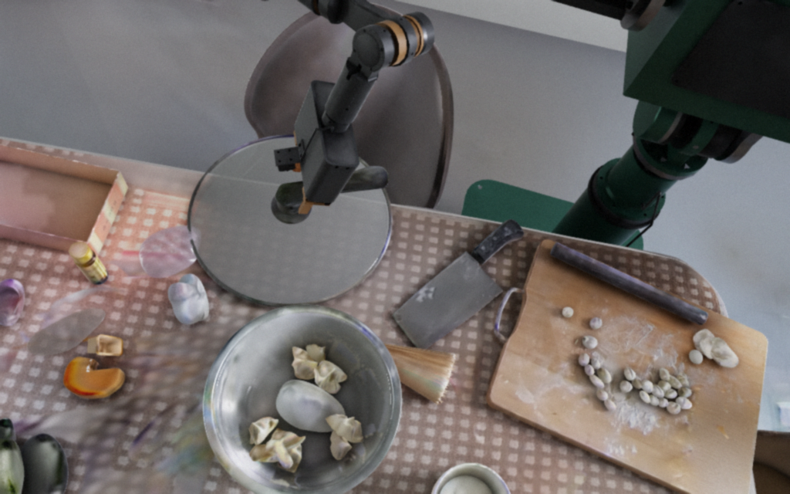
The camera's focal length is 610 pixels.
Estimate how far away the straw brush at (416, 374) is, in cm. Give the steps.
Physical size ≈ 6.0 cm
Endpoints: (414, 390), (421, 348)
Size in pixels = √((421 - 414)² + (390 - 348)²) = 43 px
Depth = focal length × physical size / size in pixels = 610 × 6.0 / 43 = 85.1 cm
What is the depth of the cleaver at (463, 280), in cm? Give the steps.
Physical size ≈ 8.6 cm
Endpoints: (449, 264), (484, 306)
Size in pixels = √((484 - 449)² + (306 - 264)²) = 55 px
Depth = focal length × physical size / size in pixels = 610 × 8.6 / 55 = 95.4 cm
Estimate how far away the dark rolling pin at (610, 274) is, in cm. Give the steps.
Physical size ≈ 26.6 cm
Endpoints: (552, 247), (706, 320)
Size in pixels = √((706 - 552)² + (320 - 247)²) = 170 px
Depth = focal length × physical size / size in pixels = 610 × 26.6 / 170 = 95.4 cm
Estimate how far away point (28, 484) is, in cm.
76.4
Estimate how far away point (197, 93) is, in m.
1.965
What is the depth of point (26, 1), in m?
2.031
